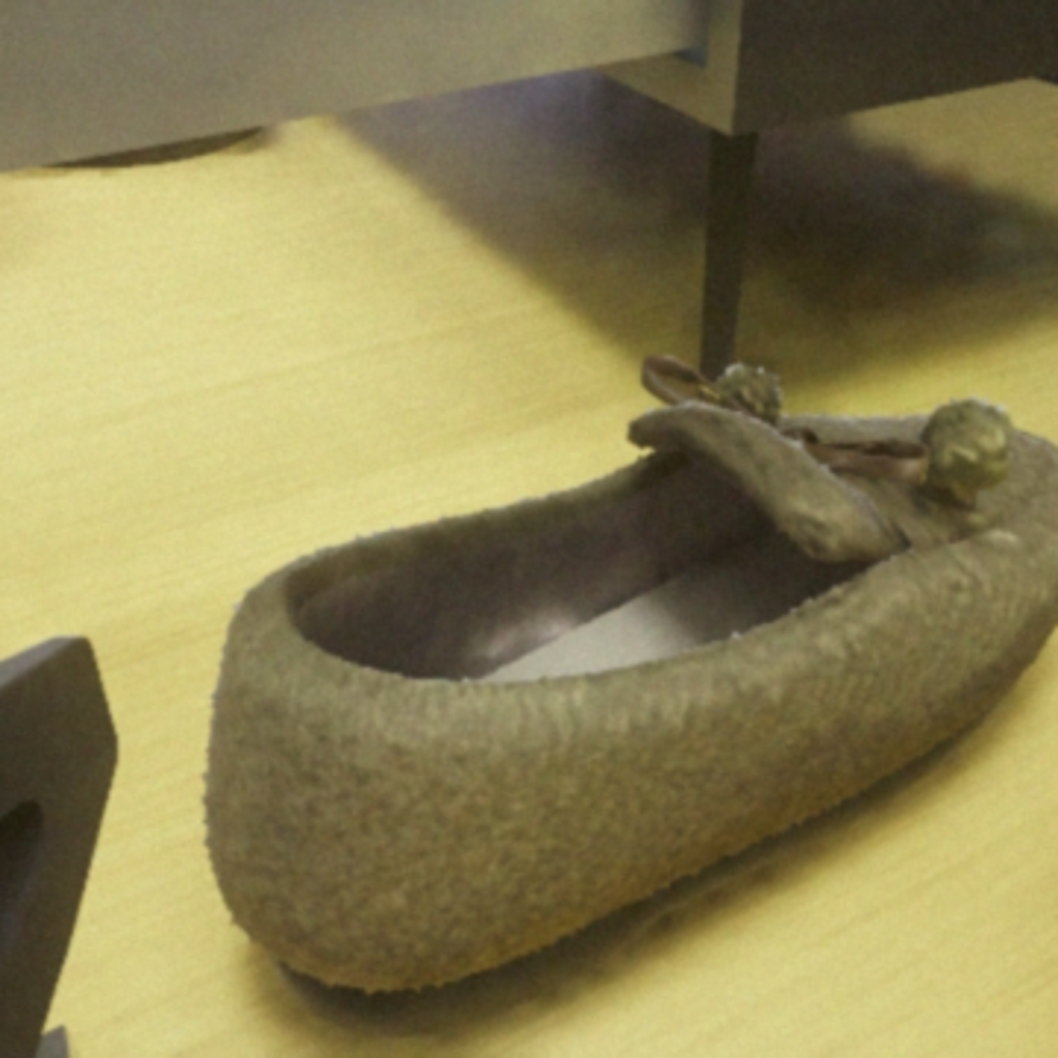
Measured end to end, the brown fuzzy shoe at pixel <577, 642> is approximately 19cm.
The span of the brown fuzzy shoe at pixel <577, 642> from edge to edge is 9cm.
